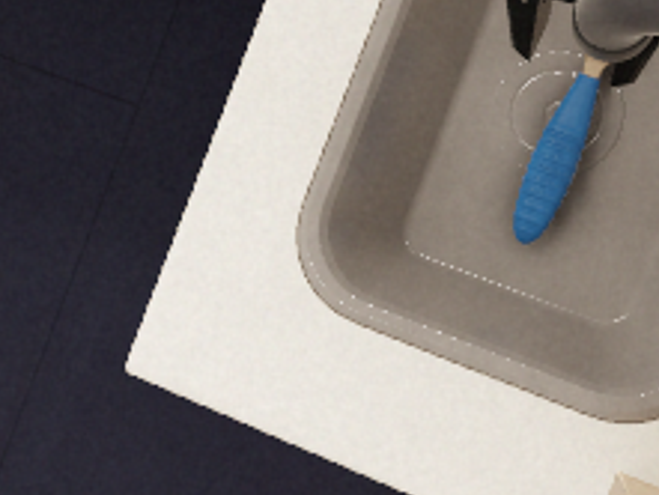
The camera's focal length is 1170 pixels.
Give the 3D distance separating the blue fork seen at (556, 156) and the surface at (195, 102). Roughly 23.9 in.
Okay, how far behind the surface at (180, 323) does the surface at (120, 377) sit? Around 21.6 in deeper.
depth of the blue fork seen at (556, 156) I'd estimate 22.1 in.
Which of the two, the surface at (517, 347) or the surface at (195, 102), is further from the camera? The surface at (195, 102) is deeper.
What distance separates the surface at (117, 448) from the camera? Roughly 43.2 in from the viewpoint.
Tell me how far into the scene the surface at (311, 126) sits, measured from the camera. Estimated at 21.6 in.
